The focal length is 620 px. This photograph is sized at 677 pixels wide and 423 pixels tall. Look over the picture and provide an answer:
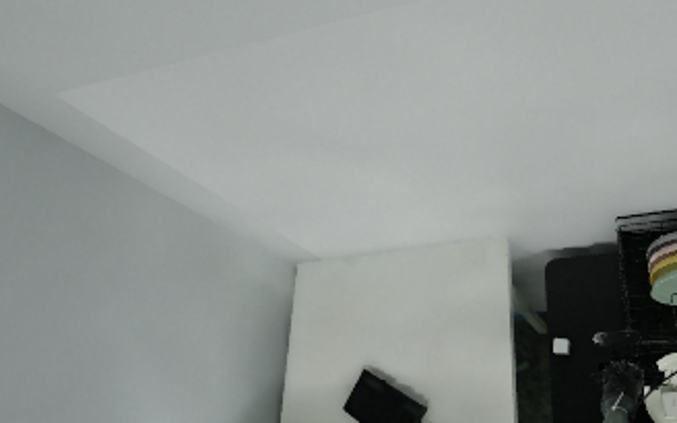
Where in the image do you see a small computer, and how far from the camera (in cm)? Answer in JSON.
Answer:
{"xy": [378, 415], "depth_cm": 142.6}

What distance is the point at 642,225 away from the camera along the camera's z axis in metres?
1.362

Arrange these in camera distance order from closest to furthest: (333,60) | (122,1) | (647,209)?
(122,1) < (333,60) < (647,209)

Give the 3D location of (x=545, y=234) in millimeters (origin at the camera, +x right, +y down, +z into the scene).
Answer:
(506, 56, 1449)

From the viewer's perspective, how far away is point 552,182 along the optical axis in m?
1.205

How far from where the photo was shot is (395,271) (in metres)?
1.586

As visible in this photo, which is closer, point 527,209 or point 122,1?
point 122,1

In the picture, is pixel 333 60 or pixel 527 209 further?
pixel 527 209

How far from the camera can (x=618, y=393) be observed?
3.085ft

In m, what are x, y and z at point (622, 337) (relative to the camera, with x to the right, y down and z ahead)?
(0.552, 0.247, 1.128)

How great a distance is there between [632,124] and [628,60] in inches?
7.14

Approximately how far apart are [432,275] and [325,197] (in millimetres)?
365

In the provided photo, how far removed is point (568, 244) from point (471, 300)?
29.9 cm

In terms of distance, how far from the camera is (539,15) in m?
0.786

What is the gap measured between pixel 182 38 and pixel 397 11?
1.000 feet

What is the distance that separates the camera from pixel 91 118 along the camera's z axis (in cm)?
114.4

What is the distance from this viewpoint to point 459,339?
142.8cm

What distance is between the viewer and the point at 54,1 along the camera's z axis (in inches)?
34.74
